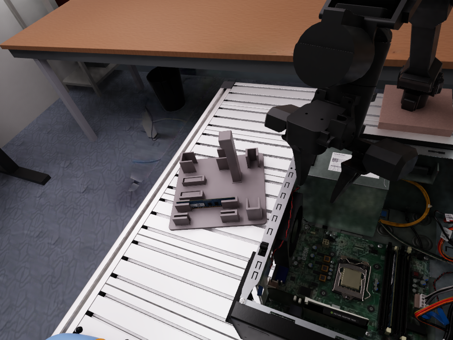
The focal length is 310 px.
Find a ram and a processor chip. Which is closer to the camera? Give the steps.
Ram: pixel (197, 203), depth ≈ 69.7 cm
Processor chip: pixel (347, 276), depth ≈ 53.2 cm
Compare the depths: 53.2 < 69.7
Closer to the camera: processor chip
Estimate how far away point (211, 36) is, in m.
1.35
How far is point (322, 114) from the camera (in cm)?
34.1
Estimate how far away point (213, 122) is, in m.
0.92
